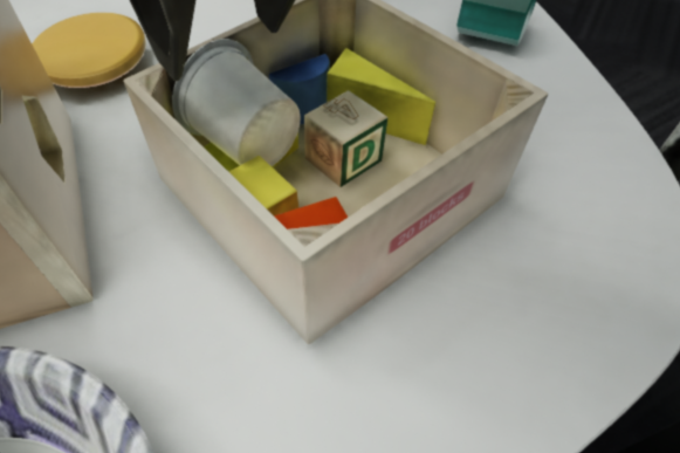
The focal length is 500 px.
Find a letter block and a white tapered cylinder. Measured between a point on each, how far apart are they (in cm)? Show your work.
Letter block: at (342, 128), depth ≈ 24.2 cm
White tapered cylinder: at (214, 103), depth ≈ 22.5 cm
Offset across the image ≈ 6.0 cm
Depth offset = 24.2 − 22.5 = 1.7 cm
Total distance = √(offset across the image² + depth offset²) = √(6.0² + 1.7²) = 6.2 cm
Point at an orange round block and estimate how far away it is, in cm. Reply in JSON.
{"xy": [61, 52], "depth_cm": 31.7}
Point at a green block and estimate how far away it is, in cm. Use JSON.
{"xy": [502, 18], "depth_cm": 30.6}
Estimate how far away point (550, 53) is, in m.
0.32
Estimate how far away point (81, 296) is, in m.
0.23
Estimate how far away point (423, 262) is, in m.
0.24
